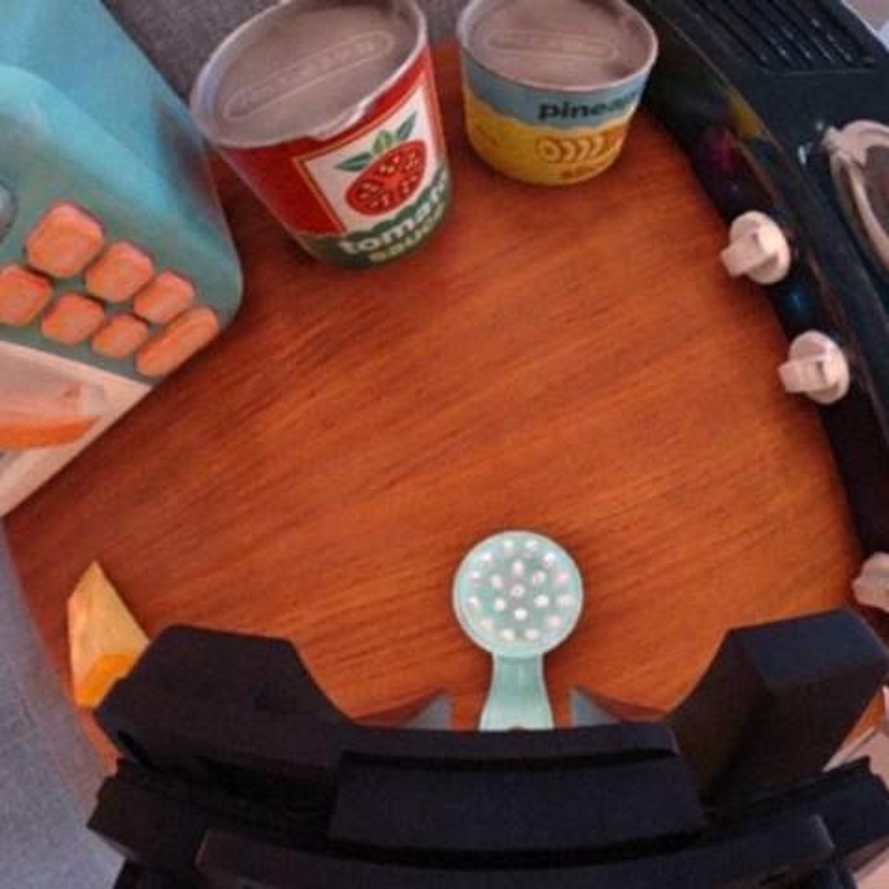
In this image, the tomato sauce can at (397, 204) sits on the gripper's left.
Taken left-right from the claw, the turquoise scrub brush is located 0.3 cm to the right.
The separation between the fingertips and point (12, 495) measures 24.9 cm.
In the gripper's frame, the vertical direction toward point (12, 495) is up.
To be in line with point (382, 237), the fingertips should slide 4.2 cm to the left.
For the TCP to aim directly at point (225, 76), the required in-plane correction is 8.3 cm to the left and 19.7 cm up.
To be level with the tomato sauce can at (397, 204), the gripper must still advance 4.3 cm.
